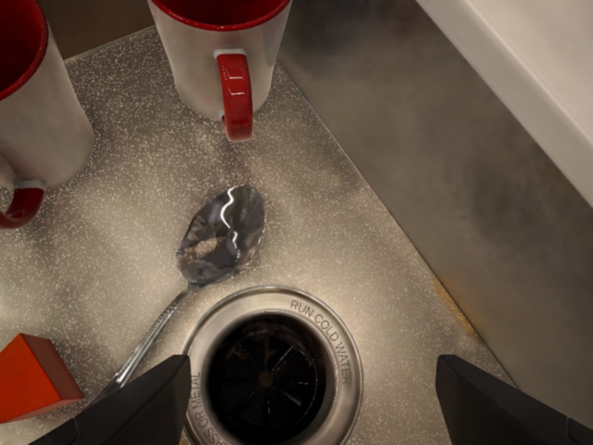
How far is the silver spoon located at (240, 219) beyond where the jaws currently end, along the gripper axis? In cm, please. Around 20.3 centimetres to go.
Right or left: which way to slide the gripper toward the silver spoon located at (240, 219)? The answer is left.
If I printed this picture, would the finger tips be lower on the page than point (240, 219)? Yes.
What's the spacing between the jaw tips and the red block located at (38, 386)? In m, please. 0.191 metres from the fingertips.
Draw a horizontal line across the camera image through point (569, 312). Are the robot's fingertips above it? No.
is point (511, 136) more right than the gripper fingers yes
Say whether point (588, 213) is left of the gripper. no
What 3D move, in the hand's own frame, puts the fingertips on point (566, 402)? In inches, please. Move the gripper 6.2 inches to the right, 4.1 inches down and 5.1 inches forward.
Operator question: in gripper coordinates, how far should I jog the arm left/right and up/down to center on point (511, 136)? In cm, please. The alignment correction needed for point (511, 136) in gripper coordinates is 9.4 centimetres to the right and 5.6 centimetres up.
